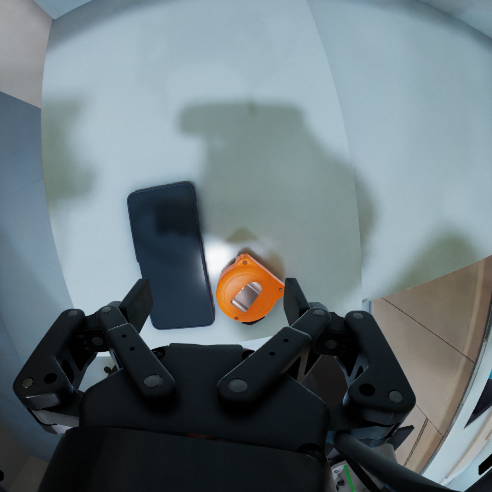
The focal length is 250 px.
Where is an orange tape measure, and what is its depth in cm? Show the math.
Location: (243, 289)
Endpoints: (226, 315), (266, 268)
Apparent size = sqrt((266 - 226)^2 + (315 - 268)^2) = 62 px
Actual size: about 6.8 cm
Distance from the camera = focal length * actual size / apparent size = 250 * 6.8 / 62 = 27.4 cm
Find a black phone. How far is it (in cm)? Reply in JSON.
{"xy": [164, 222], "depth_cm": 25.9}
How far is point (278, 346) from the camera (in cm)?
8.2
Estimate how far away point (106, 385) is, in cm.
6.5
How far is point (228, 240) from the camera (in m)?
0.28
